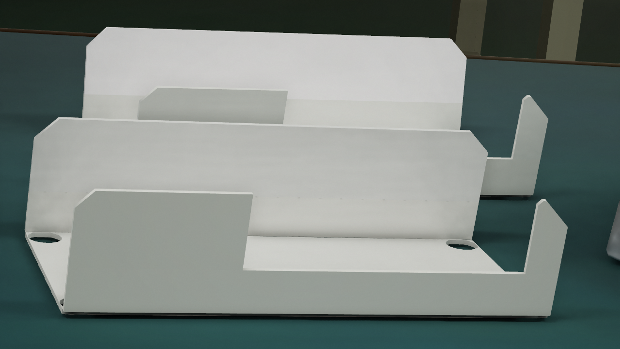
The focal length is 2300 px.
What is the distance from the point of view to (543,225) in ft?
1.492

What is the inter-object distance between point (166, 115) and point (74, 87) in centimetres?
10.1

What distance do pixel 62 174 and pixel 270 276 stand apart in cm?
5.8

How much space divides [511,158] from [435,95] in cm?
5.0

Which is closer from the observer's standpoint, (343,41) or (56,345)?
(56,345)

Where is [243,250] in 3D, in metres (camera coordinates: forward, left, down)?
(0.440, 0.013, 0.014)

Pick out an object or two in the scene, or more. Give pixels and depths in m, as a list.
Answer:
- folded white panel (181, 199): 0.432 m

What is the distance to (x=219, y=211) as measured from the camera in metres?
0.435

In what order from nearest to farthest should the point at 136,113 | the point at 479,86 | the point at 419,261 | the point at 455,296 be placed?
1. the point at 455,296
2. the point at 419,261
3. the point at 136,113
4. the point at 479,86

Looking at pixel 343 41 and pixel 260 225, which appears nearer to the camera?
pixel 260 225

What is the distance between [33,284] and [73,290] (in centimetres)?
2.1

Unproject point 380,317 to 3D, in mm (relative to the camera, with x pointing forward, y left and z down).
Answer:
(456, -14, 28)

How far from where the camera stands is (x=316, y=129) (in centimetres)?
48.7

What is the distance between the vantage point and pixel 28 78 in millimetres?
612

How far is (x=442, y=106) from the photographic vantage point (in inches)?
23.17

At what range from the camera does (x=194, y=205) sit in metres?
0.434

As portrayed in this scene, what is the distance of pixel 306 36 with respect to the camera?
57.3 cm

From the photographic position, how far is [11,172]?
1.726 ft
